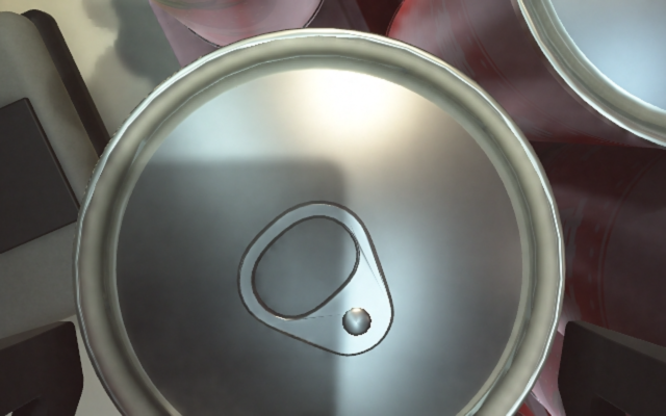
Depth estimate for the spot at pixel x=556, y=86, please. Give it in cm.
Maybe 11.4 centimeters.
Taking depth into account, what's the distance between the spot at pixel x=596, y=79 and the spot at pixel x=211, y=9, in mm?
Around 131 millimeters, point to point.
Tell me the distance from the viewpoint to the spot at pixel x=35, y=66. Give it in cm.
That's 98.9 centimeters.
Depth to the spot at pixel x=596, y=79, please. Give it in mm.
Close to 109 millimeters.
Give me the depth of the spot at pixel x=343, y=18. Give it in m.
The depth is 0.315 meters.
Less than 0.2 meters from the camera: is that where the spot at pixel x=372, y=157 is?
Yes
